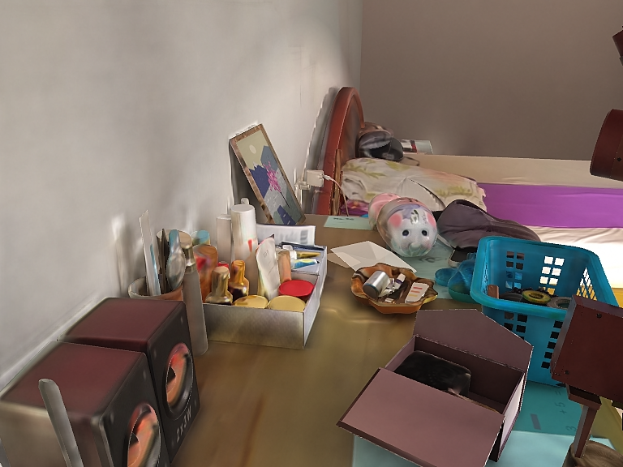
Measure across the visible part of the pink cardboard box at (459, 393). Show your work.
Physical size ≈ 15.9 cm
Opposite edges: (390, 360), (515, 420)
Size in the image = √((515 − 390)² + (420 − 360)²) = 139 px
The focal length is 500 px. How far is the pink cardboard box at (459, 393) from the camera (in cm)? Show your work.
Depth = focal length × physical size / size in the image = 500 × 15.9 / 139 = 57.2 cm
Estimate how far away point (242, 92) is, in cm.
109.6
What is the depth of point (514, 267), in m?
0.815
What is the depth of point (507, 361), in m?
0.608
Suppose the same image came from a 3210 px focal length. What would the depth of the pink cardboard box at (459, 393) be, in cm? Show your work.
Depth = focal length × physical size / size in the image = 3210 × 15.9 / 139 = 367.2 cm
